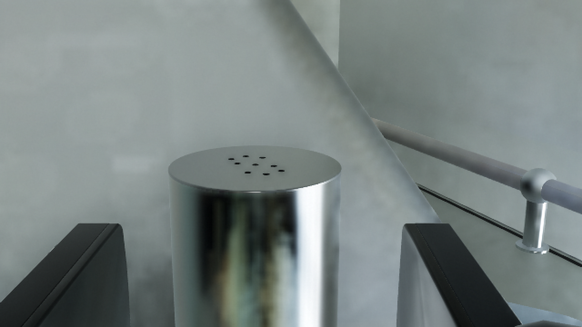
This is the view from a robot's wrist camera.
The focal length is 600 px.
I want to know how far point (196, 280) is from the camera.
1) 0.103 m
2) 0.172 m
1
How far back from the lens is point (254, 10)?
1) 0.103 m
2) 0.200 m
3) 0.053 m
2
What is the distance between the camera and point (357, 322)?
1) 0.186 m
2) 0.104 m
1
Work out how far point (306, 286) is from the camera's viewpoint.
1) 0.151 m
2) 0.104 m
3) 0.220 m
2
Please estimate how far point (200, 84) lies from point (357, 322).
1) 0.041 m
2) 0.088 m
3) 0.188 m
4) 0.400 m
2
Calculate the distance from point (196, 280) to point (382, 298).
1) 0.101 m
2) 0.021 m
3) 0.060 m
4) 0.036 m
1
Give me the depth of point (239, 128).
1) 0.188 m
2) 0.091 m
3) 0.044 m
1
